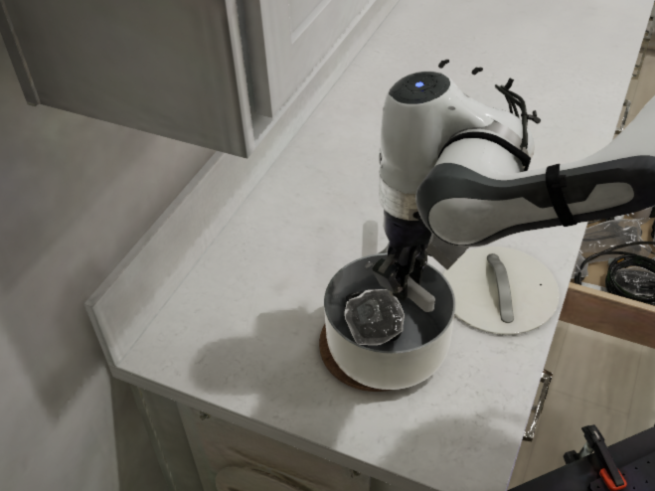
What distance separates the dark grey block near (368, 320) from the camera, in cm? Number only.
121.6
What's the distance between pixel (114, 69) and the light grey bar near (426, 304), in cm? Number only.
53.1
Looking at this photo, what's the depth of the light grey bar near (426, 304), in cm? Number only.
109.0
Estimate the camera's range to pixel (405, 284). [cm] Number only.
107.0
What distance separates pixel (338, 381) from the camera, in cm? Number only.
121.2
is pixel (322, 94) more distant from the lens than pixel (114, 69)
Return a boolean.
True
